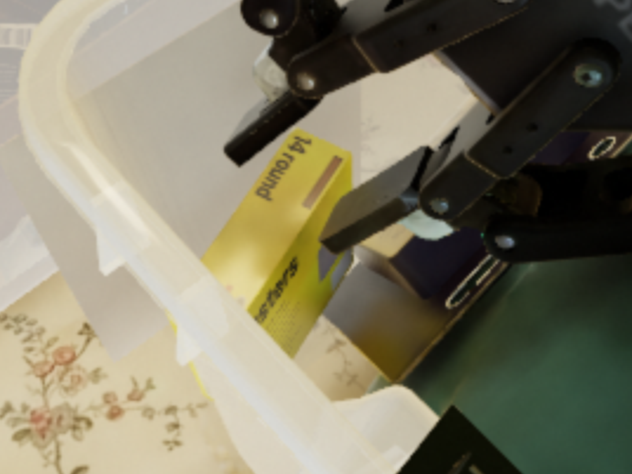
As far as I can tell, the surface at (543,196) is 26.1 cm from the camera.
Given the surface at (595,137) and the surface at (626,385), the farther one from the lens is the surface at (595,137).
The camera is separated from the surface at (527,291) by 27.7 cm.
For the surface at (152,409) versus the surface at (262,121), the deeper object is the surface at (152,409).
The real-world distance between the surface at (595,137) and the surface at (543,196) is approximately 7.0 cm.
Seen from the camera, the surface at (135,430) lies at a depth of 41.5 cm.
